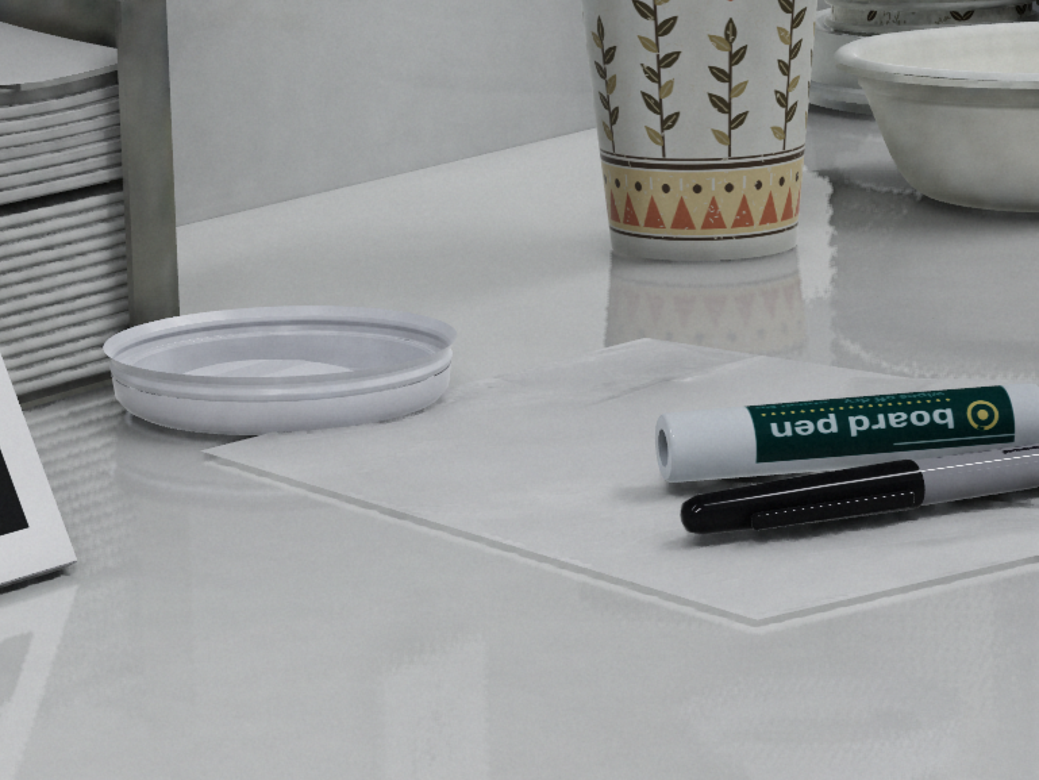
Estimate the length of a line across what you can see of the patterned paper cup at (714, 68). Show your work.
True size ~ 7.3 cm
Opposite edges: (589, 68), (811, 68)
Apparent size = 811 - 589 = 222 px
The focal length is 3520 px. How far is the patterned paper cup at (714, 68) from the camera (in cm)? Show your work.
Depth = focal length * true size / apparent size = 3520 * 7.3 / 222 = 115.7 cm
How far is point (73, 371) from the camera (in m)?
1.00
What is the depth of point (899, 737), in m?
0.66
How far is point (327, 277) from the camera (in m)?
1.16
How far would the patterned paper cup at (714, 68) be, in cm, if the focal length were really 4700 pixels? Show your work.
Depth = focal length * true size / apparent size = 4700 * 7.3 / 222 = 154.5 cm
